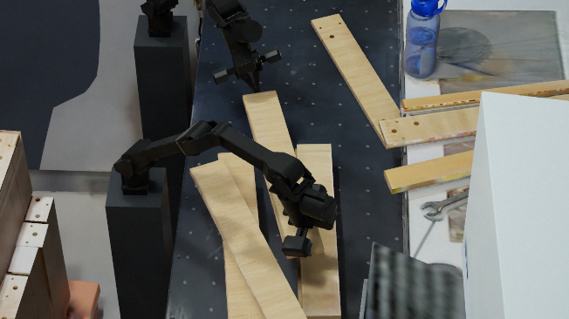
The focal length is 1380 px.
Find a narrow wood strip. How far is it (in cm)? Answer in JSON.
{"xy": [451, 102], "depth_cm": 365.5}
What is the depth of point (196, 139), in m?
3.15
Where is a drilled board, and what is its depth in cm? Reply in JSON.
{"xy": [435, 122], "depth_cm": 360.5}
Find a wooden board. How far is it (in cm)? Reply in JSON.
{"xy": [239, 234], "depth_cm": 333.0}
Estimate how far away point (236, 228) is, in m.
3.34
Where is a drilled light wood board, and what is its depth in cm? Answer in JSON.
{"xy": [359, 82], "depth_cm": 389.7}
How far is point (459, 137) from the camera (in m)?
3.58
